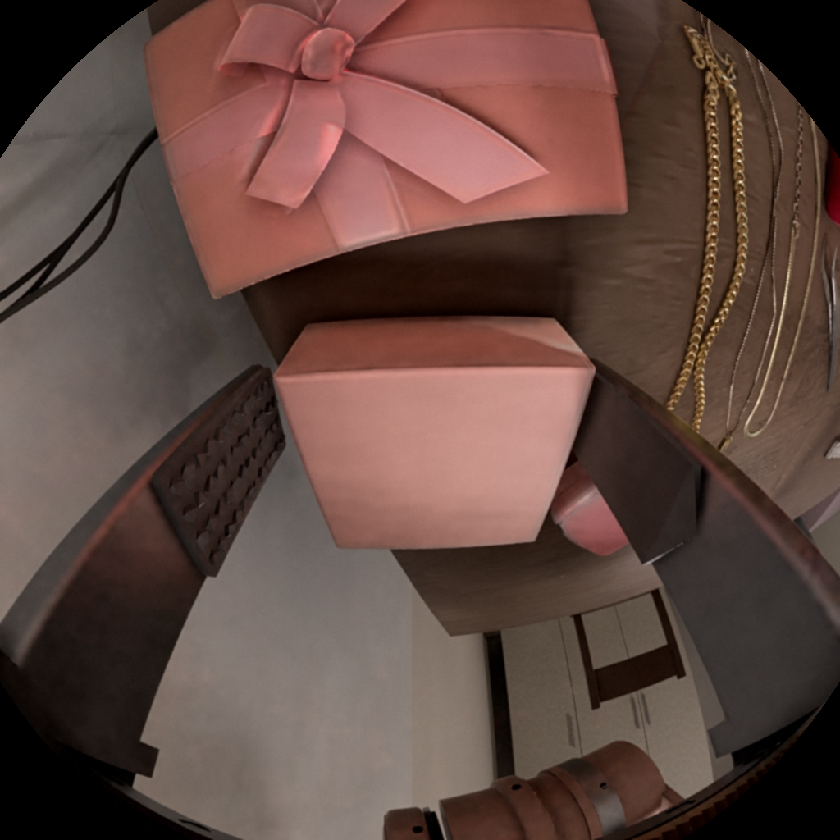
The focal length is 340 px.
In this wrist-cam shot, is the flat gold snake necklace at (767, 377) right of the fingers?
a. No
b. Yes
b

Robot, is the surface at (752, 234) under 170 mm from your finger tips?
a. No
b. Yes
b

the move, not forward, that aims the claw at the surface at (734, 217)?
a. left: 104 mm and down: 68 mm
b. left: 104 mm and up: 68 mm
c. right: 104 mm and up: 68 mm
d. right: 104 mm and down: 68 mm
c

up or down in the picture so the gripper points at the surface at (517, 238)
a. down
b. up
b

Is the gripper currently to the right of the surface at (517, 238), so that it must move left?
a. Yes
b. No
b

What advance is still needed to bring the fingertips level with the flat gold snake necklace at (767, 377) in millimetres?
16 mm

